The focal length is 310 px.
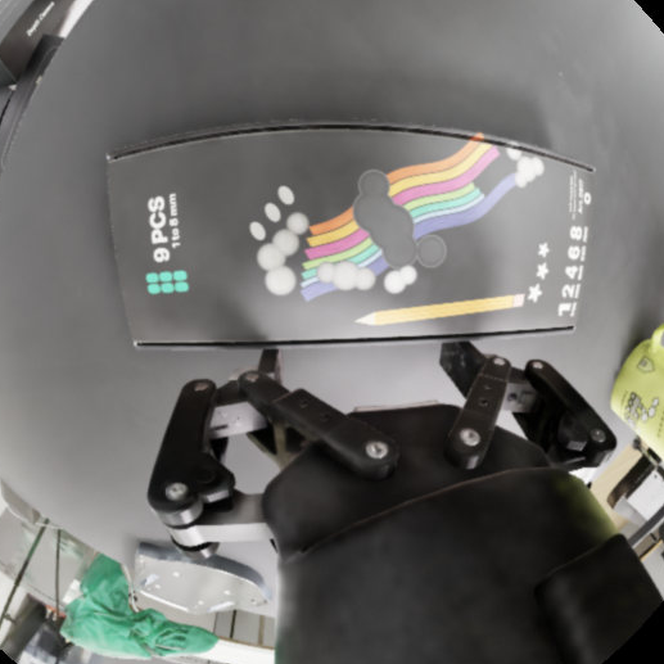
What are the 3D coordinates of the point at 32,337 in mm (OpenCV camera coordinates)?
(-226, 8, 160)

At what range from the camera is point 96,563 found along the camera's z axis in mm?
595

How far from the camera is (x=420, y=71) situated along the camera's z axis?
0.118 meters

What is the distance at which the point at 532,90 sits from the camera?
4.75 inches

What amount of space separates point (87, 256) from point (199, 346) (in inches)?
3.92

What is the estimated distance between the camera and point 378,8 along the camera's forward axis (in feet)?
0.331

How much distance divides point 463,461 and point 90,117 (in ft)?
0.770

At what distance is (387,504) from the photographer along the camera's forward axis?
65 mm

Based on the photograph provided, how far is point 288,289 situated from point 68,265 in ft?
0.490

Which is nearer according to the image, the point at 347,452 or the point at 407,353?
the point at 347,452

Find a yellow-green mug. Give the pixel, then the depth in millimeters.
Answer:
(653, 371), 173 millimeters

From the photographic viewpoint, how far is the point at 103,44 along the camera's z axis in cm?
9.0

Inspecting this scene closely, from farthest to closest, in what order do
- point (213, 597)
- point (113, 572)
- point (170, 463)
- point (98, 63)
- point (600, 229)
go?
point (113, 572), point (213, 597), point (600, 229), point (98, 63), point (170, 463)

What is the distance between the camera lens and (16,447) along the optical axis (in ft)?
0.684

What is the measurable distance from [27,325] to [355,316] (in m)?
0.240

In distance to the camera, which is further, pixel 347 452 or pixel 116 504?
pixel 116 504

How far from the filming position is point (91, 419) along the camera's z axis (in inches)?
7.52

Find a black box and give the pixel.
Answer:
(274, 275)

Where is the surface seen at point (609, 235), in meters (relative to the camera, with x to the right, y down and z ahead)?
(0.207, -0.066, 0.159)
